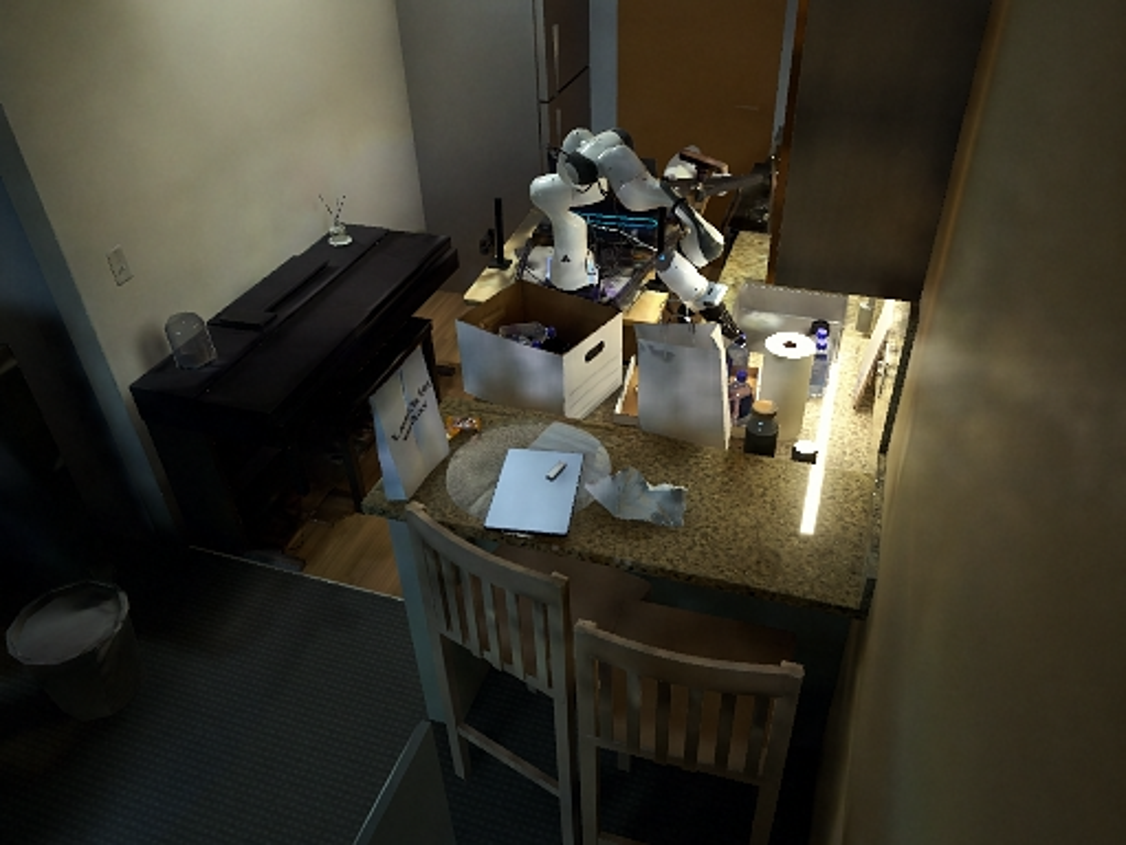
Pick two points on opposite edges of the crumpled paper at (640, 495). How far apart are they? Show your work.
True size: about 24.5 cm
Edges: (583, 485), (685, 503)
Size in pixels = sqrt((685 - 583)^2 + (503 - 485)^2) = 104 px
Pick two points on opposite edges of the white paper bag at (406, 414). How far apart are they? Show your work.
True size: about 31.4 cm
Edges: (398, 367), (419, 486)
Size in pixels = sqrt((419 - 398)^2 + (486 - 367)^2) = 121 px
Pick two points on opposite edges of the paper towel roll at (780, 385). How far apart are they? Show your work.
True size: about 12.9 cm
Edges: (761, 382), (808, 390)
Size in pixels = sqrt((808 - 761)^2 + (390 - 382)^2) = 48 px
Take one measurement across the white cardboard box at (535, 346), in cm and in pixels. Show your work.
True size: about 50.1 cm
Edges: (457, 333), (622, 361)
Size in pixels = sqrt((622 - 457)^2 + (361 - 333)^2) = 167 px
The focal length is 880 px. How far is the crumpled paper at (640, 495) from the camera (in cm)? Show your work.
Depth = focal length * true size / size in pixels = 880 * 24.5 / 104 = 207.3 cm
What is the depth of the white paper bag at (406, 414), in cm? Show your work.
Depth = focal length * true size / size in pixels = 880 * 31.4 / 121 = 228.4 cm
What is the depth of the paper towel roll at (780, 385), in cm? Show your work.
Depth = focal length * true size / size in pixels = 880 * 12.9 / 48 = 236.5 cm
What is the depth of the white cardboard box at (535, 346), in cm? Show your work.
Depth = focal length * true size / size in pixels = 880 * 50.1 / 167 = 264.0 cm
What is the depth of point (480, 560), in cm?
185.2
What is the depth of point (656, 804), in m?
2.528
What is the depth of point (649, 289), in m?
3.084
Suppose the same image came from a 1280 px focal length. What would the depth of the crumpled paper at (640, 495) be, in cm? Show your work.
Depth = focal length * true size / size in pixels = 1280 * 24.5 / 104 = 301.5 cm
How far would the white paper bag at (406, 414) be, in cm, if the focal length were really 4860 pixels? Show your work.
Depth = focal length * true size / size in pixels = 4860 * 31.4 / 121 = 1261.2 cm
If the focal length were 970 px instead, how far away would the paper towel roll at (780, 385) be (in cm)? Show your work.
Depth = focal length * true size / size in pixels = 970 * 12.9 / 48 = 260.7 cm
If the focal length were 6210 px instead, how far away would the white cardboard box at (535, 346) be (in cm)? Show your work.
Depth = focal length * true size / size in pixels = 6210 * 50.1 / 167 = 1863.0 cm
